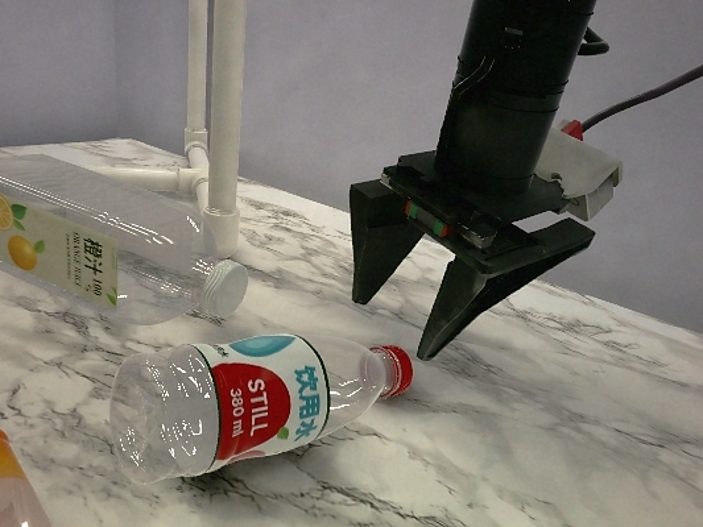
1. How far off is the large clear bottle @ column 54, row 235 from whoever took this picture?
Looks like 14.4 inches.
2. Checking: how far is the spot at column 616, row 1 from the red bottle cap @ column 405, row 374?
I get 16.9 inches.
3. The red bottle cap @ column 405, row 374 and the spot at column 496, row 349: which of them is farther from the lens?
The spot at column 496, row 349 is further away.
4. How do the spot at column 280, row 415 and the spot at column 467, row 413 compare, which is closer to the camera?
The spot at column 280, row 415, by the look of it.
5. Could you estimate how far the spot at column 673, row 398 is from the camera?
Roughly 15.7 inches from the viewpoint.
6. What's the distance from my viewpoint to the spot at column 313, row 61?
I'd say 27.6 inches.
